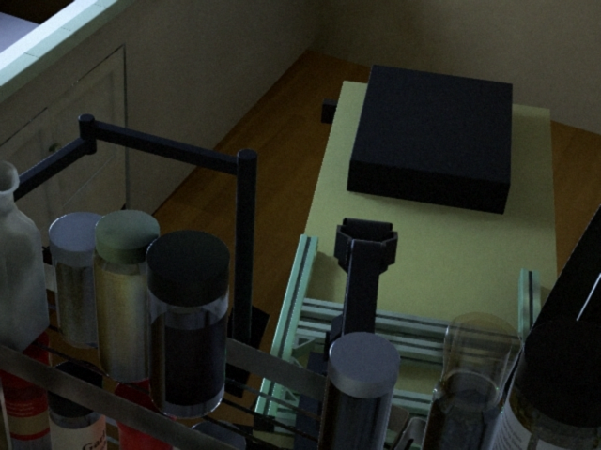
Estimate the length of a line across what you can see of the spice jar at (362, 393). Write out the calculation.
Physical span ≈ 4.1 cm
Edges: (326, 389), (392, 397)
Span in the image = √((392 − 326)² + (397 − 389)²) = 66 px
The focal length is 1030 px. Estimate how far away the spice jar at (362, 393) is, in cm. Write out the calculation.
Distance from the camera = focal length × physical span / span in the image = 1030 × 4.1 / 66 = 64.0 cm
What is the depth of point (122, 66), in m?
2.973
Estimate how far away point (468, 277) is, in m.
2.158
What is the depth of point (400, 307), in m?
2.072
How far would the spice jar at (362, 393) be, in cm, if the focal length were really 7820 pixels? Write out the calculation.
Distance from the camera = focal length × physical span / span in the image = 7820 × 4.1 / 66 = 485.8 cm
